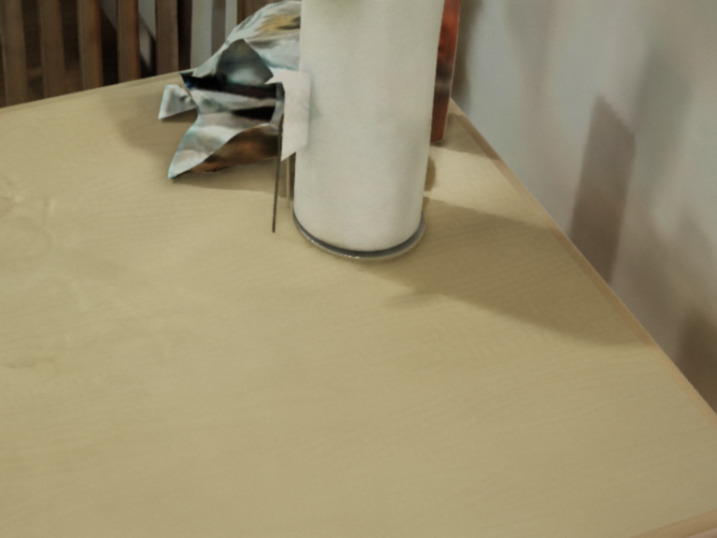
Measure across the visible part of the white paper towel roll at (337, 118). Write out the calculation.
Physical size ≈ 13.8 cm
Edge pixels: (283, 113), (431, 128)
Size in the image = √((431 − 283)² + (128 − 113)²) = 149 px
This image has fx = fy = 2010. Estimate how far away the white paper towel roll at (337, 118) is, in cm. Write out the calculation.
Depth = focal length × physical size ÷ size in the image = 2010 × 13.8 ÷ 149 = 186.2 cm
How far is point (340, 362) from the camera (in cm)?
179.2
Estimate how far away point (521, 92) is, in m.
2.193
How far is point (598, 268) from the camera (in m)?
2.122
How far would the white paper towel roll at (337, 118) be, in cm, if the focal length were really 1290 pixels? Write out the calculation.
Depth = focal length × physical size ÷ size in the image = 1290 × 13.8 ÷ 149 = 119.5 cm
